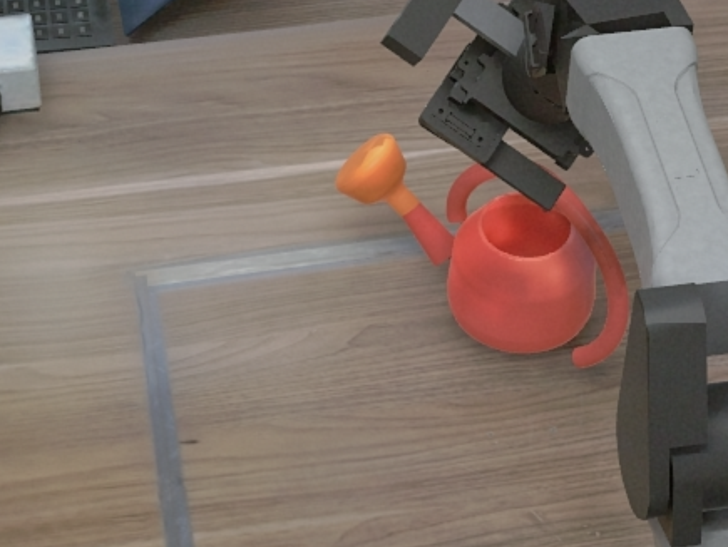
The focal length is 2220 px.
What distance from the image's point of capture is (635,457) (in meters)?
1.085

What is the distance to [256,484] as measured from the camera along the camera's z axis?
5.055ft

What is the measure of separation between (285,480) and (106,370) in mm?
166

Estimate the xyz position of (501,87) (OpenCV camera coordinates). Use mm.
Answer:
(84, -114, 1358)

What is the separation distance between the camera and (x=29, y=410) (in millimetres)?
1585

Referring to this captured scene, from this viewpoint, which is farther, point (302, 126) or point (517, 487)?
point (302, 126)

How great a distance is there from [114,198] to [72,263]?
7.5 cm

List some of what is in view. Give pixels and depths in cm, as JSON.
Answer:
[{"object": "red watering can", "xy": [544, 300], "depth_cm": 157.9}]

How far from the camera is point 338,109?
1.804 metres

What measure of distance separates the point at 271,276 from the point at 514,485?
0.865 ft

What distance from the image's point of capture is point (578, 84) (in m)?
1.169

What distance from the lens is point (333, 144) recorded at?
5.824 feet

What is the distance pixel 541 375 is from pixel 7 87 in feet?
1.633

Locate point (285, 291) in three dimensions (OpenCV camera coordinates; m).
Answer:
(-0.059, 0.014, 1.665)

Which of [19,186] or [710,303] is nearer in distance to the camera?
[710,303]

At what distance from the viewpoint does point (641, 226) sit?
3.620 feet

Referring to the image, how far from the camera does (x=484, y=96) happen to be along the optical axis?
53.36 inches

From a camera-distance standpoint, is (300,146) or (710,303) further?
(300,146)
